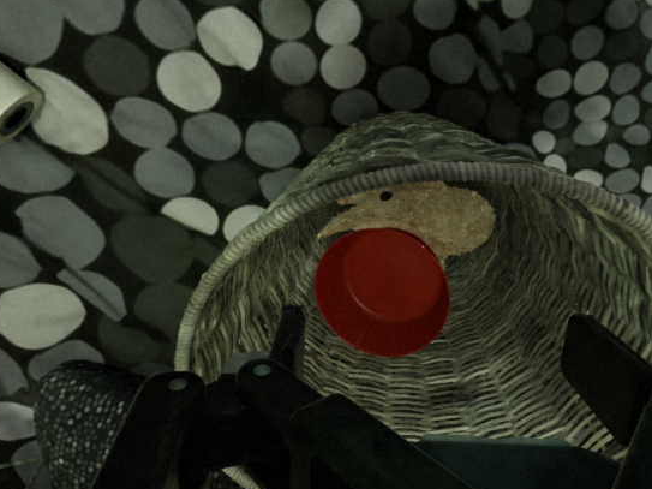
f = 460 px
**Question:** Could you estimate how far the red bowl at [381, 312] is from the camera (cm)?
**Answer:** 45.3 centimeters

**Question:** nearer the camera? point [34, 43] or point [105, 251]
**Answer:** point [34, 43]

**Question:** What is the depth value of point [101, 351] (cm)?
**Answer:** 54.1 centimeters

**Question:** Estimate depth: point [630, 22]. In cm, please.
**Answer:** 39.7 centimeters

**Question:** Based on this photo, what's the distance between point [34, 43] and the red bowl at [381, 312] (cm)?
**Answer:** 38.3 centimeters

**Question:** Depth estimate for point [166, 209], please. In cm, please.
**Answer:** 46.5 centimeters

